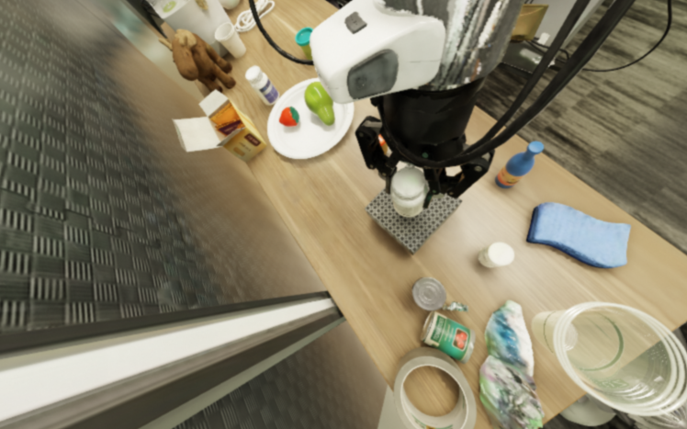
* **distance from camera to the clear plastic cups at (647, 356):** 231 millimeters
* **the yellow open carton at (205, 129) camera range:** 522 millimeters
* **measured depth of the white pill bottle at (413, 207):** 292 millimeters
